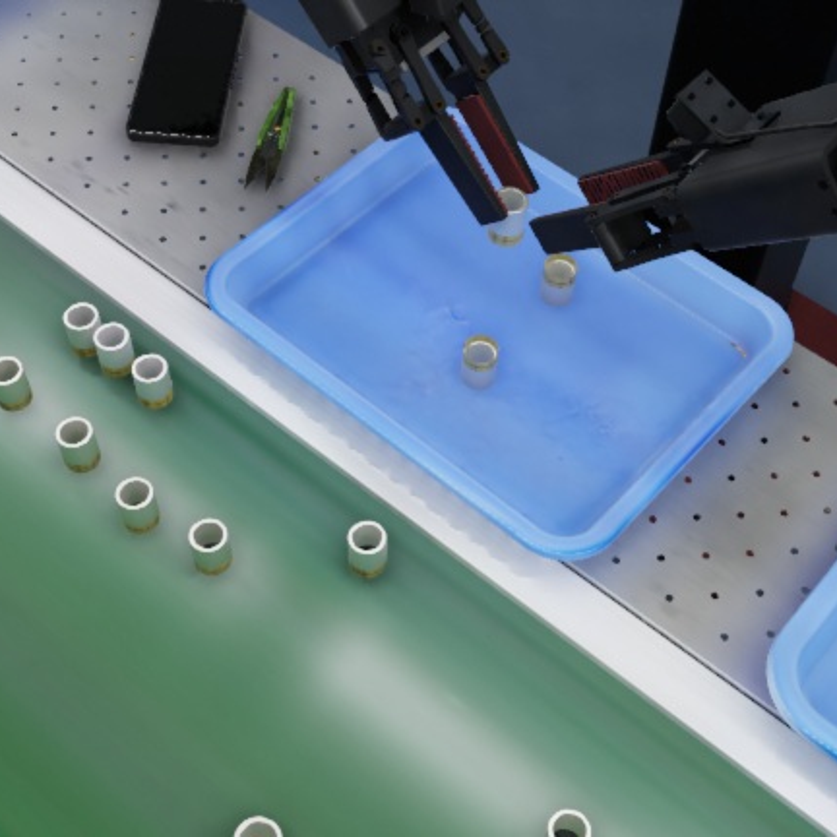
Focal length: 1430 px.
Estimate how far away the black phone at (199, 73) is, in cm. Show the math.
Actual span: about 7.4 cm
Endpoints: (143, 61), (233, 81)
Span in the image = sqrt((233 - 143)^2 + (81 - 61)^2) = 92 px
Distance from the camera = focal length * actual span / span in the image = 1430 * 7.4 / 92 = 115.0 cm
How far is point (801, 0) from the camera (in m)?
1.262
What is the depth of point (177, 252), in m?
1.015
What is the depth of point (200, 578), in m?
0.873
